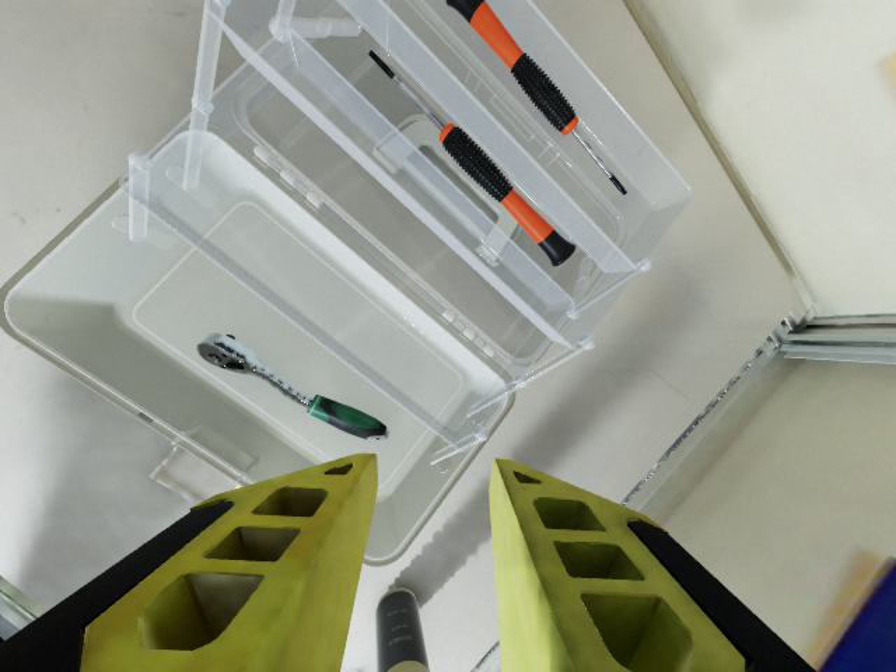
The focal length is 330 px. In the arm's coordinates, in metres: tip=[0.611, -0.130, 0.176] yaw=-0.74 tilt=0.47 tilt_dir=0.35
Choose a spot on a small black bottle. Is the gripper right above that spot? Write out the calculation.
Small black bottle: pixel (406, 655)
Spot straight below the gripper: (397, 392)
Error right in the picture ≈ 0.016 m
Error up in the picture ≈ -0.183 m
Picture right, in the arm's axes = (cos(yaw), sin(yaw)) = (cos(-0.74), sin(-0.74)) = (0.738, -0.674)
Picture up, in the arm's axes = (-sin(yaw), cos(yaw)) = (0.674, 0.738)
Move = error right × picture right + error up × picture up = 0.016 × (0.738, -0.674) + (-0.183) × (0.674, 0.738) = (-0.112, -0.146) m
New position = tip + move = (0.611, -0.130) + (-0.112, -0.146) = (0.499, -0.276) m
Length of the move = √((-0.112)² + (-0.146)²) = 0.184 m
Lined up (within 0.02 m)? 0.184 ≥ 0.02, so no
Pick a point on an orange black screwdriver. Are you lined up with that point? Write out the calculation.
Orange black screwdriver: pixel (482, 20)
Spot straight below the gripper: (397, 392)
Error right in the picture ≈ 0.030 m
Error up in the picture ≈ 0.203 m
Picture right, in the arm's axes = (cos(yaw), sin(yaw)) = (cos(-0.74), sin(-0.74)) = (0.738, -0.674)
Picture up, in the arm's axes = (-sin(yaw), cos(yaw)) = (0.674, 0.738)
Move = error right × picture right + error up × picture up = 0.030 × (0.738, -0.674) + 0.203 × (0.674, 0.738) = (0.159, 0.130) m
New position = tip + move = (0.611, -0.130) + (0.159, 0.130) = (0.770, 0.000) m
Length of the move = √(0.159² + 0.130²) = 0.205 m
Lined up (within 0.02 m)? 0.205 ≥ 0.02, so no
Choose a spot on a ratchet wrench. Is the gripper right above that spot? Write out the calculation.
Ratchet wrench: pixel (237, 357)
Spot straight below the gripper: (397, 392)
Error right in the picture ≈ -0.110 m
Error up in the picture ≈ 0.014 m
Picture right, in the arm's axes = (cos(yaw), sin(yaw)) = (cos(-0.74), sin(-0.74)) = (0.738, -0.674)
Picture up, in the arm's axes = (-sin(yaw), cos(yaw)) = (0.674, 0.738)
Move = error right × picture right + error up × picture up = -0.110 × (0.738, -0.674) + 0.014 × (0.674, 0.738) = (-0.072, 0.084) m
New position = tip + move = (0.611, -0.130) + (-0.072, 0.084) = (0.539, -0.046) m
Length of the move = √((-0.072)² + 0.084²) = 0.111 m
Lined up (within 0.02 m)? 0.111 ≥ 0.02, so no
